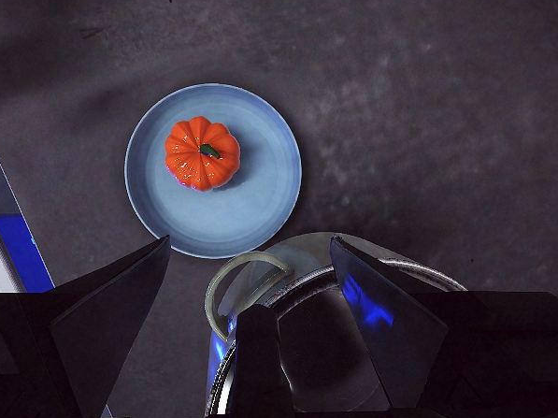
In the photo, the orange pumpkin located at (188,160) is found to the left of the gripper.
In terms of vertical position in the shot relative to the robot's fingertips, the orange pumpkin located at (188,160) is further up.
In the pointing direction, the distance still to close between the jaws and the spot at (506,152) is 199 mm.
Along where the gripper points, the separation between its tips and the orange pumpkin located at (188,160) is 119 mm.
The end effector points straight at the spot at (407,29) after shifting 217 mm to the right and 170 mm up.
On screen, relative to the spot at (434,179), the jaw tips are lower.
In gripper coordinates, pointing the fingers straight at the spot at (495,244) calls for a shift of 337 mm to the right and 104 mm down.
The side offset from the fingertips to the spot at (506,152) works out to 358 mm to the right.
